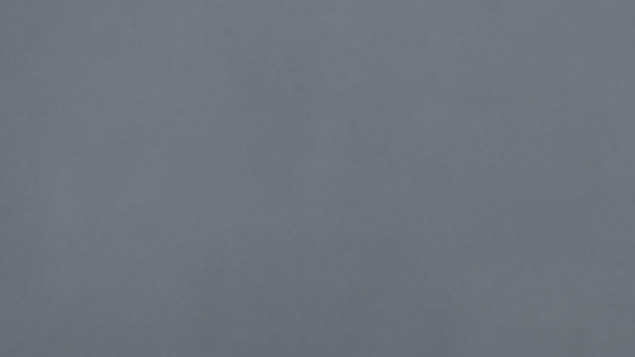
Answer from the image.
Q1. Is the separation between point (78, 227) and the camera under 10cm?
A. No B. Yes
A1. A

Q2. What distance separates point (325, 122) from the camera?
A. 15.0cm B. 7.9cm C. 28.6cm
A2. A

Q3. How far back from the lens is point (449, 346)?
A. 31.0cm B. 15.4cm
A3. B

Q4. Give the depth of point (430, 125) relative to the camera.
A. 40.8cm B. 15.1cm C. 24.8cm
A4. B

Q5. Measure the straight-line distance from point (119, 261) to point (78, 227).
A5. 0.6cm

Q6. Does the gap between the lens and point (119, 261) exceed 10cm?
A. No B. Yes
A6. B

